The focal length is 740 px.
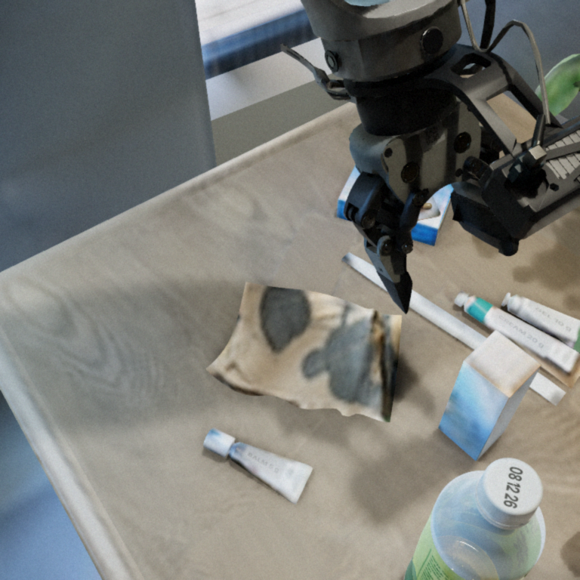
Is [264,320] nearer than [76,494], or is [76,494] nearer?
[76,494]

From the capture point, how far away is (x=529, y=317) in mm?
678

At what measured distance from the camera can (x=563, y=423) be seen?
24.77 inches

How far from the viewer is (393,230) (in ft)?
1.487

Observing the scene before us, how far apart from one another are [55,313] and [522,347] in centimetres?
43.2

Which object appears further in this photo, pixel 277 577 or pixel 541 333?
pixel 541 333

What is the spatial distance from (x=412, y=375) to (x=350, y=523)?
5.70 inches

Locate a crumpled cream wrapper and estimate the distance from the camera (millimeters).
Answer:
(343, 341), 653 millimeters

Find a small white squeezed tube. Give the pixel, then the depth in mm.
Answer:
(264, 464), 601 mm

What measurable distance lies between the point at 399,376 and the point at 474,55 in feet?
1.079

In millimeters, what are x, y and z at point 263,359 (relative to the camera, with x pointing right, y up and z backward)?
(-23, -61, -654)

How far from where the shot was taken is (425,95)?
0.406m

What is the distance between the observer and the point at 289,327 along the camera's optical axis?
25.87 inches

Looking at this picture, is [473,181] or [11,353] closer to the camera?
[473,181]

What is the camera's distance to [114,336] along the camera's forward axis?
685 millimetres

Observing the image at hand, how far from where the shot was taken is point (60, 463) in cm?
61.5

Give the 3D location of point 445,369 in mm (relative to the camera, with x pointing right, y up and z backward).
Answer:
(139, -71, -661)

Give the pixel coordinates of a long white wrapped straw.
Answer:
(432, 314)

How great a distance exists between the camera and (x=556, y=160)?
364mm

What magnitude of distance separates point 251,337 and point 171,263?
132 millimetres
